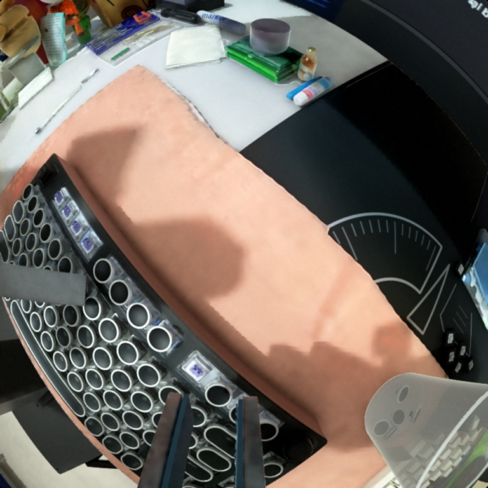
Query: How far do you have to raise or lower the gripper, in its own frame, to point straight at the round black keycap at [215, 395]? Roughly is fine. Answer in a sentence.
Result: The gripper's vertical error to the round black keycap at [215, 395], expressed in its own frame, is 1 inch down.
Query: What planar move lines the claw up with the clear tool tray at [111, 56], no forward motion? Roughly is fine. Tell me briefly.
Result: 7 inches left and 12 inches up, then it's aligned.
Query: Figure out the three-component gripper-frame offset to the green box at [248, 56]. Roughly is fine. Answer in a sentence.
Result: Move the gripper 1 inch right, 9 inches up and 7 inches forward.
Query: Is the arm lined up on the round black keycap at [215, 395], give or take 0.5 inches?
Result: no
